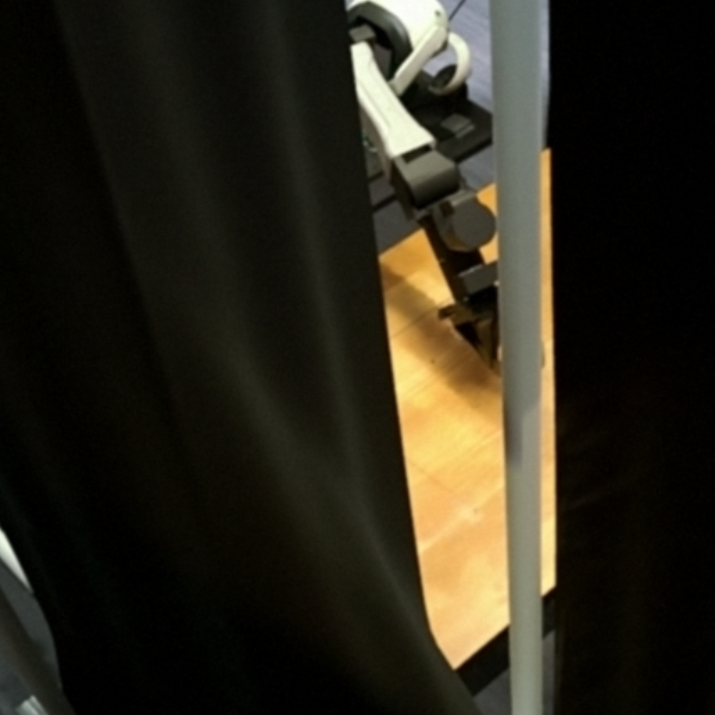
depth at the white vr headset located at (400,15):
215.8 centimetres
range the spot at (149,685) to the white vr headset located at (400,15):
106.9 centimetres
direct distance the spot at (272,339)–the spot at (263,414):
18.3 centimetres
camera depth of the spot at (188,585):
167.8 centimetres
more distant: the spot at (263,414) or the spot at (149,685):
the spot at (149,685)
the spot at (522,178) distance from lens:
79.9 centimetres
